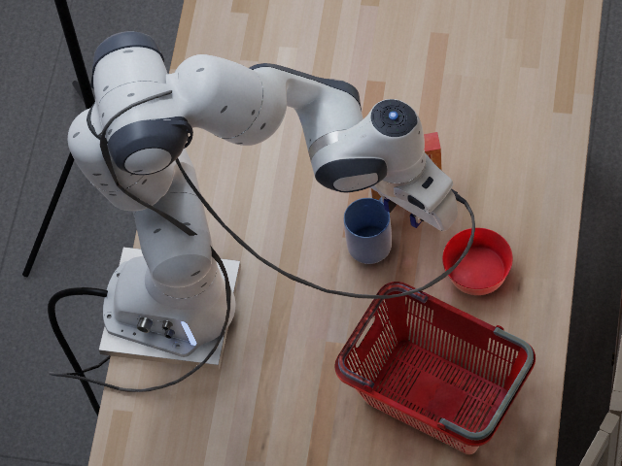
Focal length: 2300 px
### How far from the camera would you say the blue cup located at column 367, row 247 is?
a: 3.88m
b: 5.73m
a

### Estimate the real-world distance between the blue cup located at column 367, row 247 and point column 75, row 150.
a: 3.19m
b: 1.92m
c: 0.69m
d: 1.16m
c

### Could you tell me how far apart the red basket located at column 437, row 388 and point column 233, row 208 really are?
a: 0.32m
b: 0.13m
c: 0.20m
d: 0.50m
d

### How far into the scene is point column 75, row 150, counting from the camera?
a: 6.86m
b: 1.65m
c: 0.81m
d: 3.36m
d

